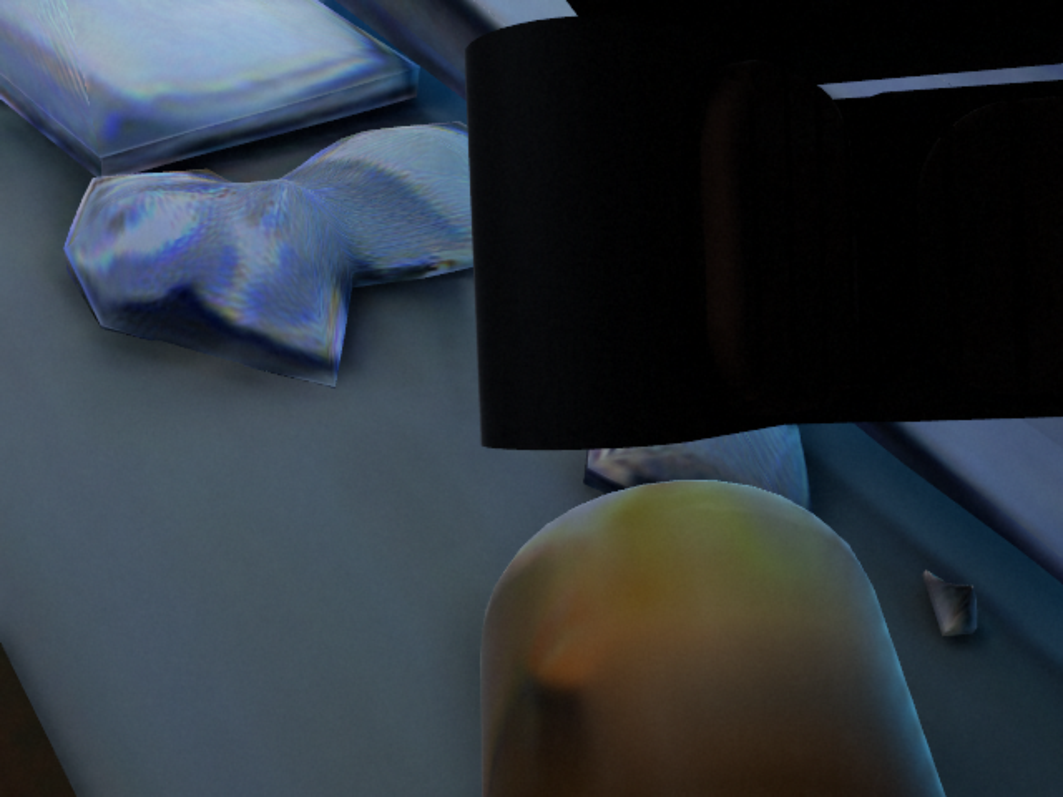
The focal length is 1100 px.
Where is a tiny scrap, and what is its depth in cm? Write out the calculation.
Location: (954, 606)
Edge pixels: (933, 606), (974, 593)
Apparent size = √((974 - 933)² + (606 - 593)²) = 43 px
Physical size ≈ 1.0 cm
Depth = focal length · physical size / apparent size = 1100 · 1.0 / 43 = 25.6 cm
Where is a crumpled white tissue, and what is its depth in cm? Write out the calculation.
Location: (273, 263)
Edge pixels: (263, 181), (298, 380)
Apparent size = √((298 - 263)² + (380 - 181)²) = 202 px
Physical size ≈ 5.3 cm
Depth = focal length · physical size / apparent size = 1100 · 5.3 / 202 = 28.9 cm
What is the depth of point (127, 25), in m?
0.338
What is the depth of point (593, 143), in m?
0.049
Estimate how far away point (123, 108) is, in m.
0.328
